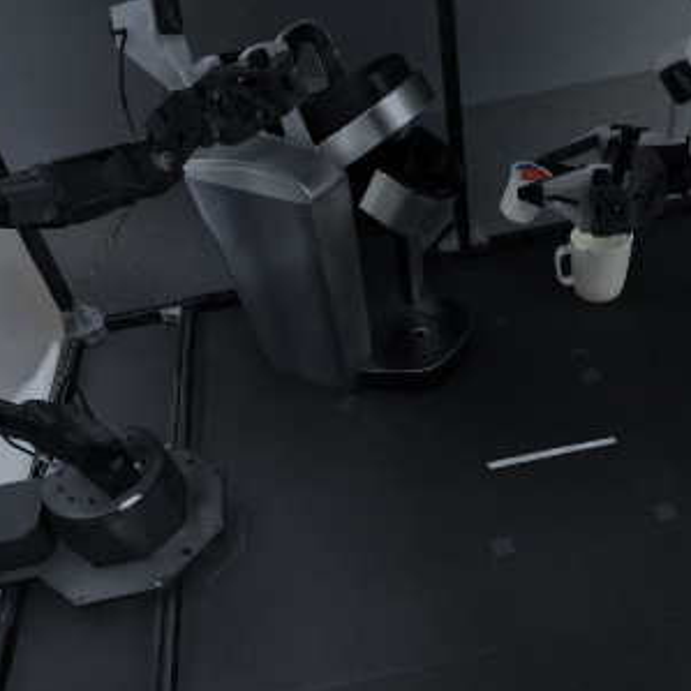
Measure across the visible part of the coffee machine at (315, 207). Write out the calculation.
Actual size ≈ 34.6 cm
Opposite edges: (247, 312), (408, 66)
Apparent size = √((408 − 247)² + (312 − 66)²) = 294 px
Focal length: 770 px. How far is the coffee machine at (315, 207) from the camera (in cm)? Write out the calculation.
Depth = focal length × actual size ÷ apparent size = 770 × 34.6 ÷ 294 = 90.6 cm
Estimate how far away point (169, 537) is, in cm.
79.3
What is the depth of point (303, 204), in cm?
78.4
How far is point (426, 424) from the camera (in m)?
0.926
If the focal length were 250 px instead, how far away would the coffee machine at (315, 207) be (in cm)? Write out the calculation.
Depth = focal length × actual size ÷ apparent size = 250 × 34.6 ÷ 294 = 29.4 cm
